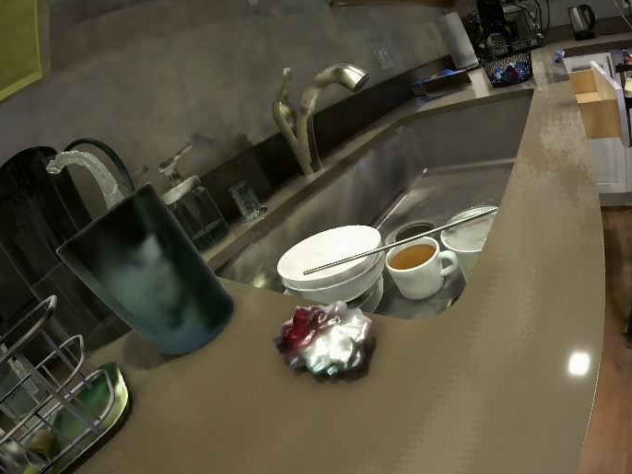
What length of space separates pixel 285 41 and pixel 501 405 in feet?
2.95

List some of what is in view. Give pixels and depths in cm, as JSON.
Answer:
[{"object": "soap dispenser", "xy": [205, 228], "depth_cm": 52.3}, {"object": "dark green container", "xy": [148, 292], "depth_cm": 23.5}, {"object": "dish rack", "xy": [97, 417], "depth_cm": 19.5}]

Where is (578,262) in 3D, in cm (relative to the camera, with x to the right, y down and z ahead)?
(17.0, 1.8, 15.9)

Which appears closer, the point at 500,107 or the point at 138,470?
the point at 138,470

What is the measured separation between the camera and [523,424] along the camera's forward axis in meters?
0.10

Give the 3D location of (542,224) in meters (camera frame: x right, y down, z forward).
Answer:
(0.178, -0.009, 0.209)

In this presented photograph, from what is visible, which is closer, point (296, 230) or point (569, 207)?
point (569, 207)

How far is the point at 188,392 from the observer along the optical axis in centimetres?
22.1

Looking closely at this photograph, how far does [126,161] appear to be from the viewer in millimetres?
514

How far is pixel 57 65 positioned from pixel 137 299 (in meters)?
0.52

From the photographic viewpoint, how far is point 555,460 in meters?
0.08

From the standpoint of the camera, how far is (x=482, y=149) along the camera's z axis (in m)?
0.77

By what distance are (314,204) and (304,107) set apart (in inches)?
7.67

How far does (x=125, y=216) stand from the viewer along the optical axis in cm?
21.6

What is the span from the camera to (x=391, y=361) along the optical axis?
0.575ft

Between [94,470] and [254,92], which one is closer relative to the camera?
[94,470]

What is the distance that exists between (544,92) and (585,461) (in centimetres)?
101.4

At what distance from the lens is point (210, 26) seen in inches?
23.96
